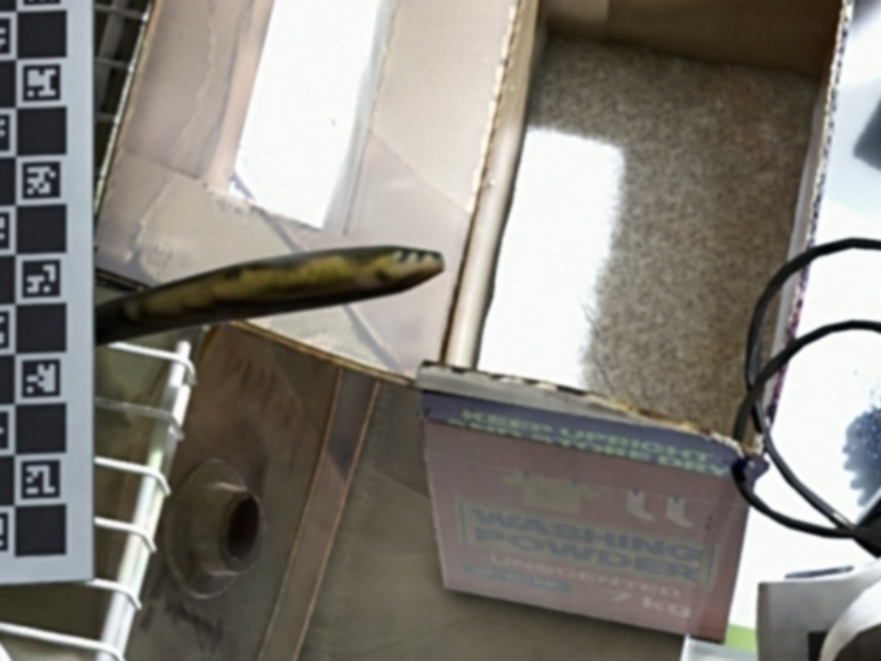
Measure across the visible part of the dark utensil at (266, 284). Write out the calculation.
Real span ≈ 2.3 cm
Edge pixels: (262, 259), (272, 316)
Span in the image = √((272 − 262)² + (316 − 259)²) = 58 px
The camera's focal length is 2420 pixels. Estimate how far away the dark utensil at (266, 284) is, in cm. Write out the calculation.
Distance = focal length × real span / span in the image = 2420 × 2.3 / 58 = 96.0 cm
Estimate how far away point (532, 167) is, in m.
1.260
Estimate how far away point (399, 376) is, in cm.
103.2
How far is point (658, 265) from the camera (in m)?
1.246
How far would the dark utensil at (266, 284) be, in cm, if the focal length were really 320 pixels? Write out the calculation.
Distance = focal length × real span / span in the image = 320 × 2.3 / 58 = 12.7 cm
